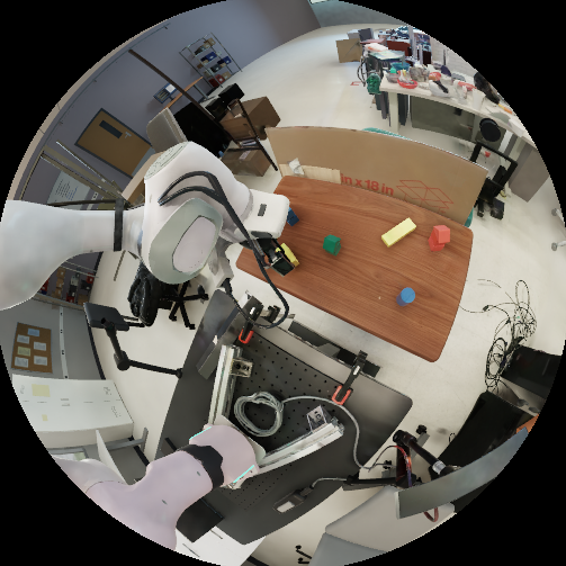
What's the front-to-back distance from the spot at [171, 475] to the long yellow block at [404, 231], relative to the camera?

0.212 metres.

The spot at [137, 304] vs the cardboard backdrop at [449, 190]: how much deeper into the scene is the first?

0.853 metres.

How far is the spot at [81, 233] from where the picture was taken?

0.162 metres.

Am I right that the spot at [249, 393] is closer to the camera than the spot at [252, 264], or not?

Yes.

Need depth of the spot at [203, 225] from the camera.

0.210 metres.

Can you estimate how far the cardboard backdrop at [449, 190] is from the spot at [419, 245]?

0.165 metres.

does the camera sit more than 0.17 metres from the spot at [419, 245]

Yes.

